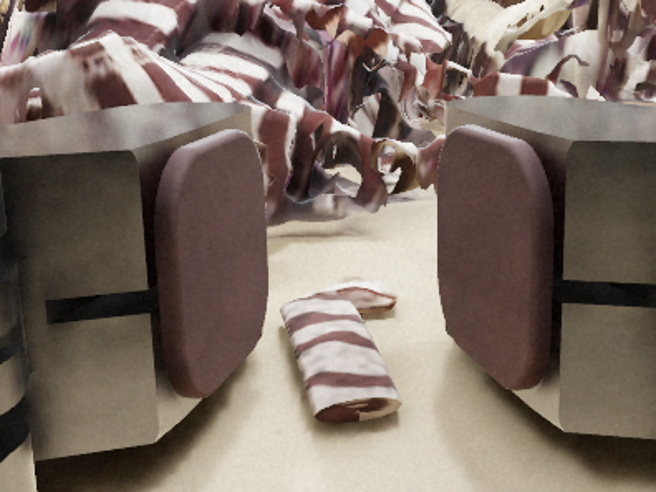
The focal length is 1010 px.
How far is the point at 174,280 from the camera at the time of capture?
0.363 feet

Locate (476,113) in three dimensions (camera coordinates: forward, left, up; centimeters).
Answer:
(12.9, -1.9, 1.7)

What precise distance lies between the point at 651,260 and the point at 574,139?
0.050 feet

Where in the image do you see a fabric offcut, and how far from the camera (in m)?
(365, 292), 0.163 m

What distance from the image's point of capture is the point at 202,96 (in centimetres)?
17.9

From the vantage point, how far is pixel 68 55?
0.157 m

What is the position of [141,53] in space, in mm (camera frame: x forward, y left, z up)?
(170, 31, 32)

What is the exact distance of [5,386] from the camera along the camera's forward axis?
0.097m

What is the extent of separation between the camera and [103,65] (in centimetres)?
16.0

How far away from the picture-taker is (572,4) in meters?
0.268

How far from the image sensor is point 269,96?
0.210 meters

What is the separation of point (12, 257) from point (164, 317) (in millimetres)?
17

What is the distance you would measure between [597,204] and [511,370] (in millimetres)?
24

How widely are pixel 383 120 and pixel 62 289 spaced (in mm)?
161

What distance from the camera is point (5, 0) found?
0.660 feet
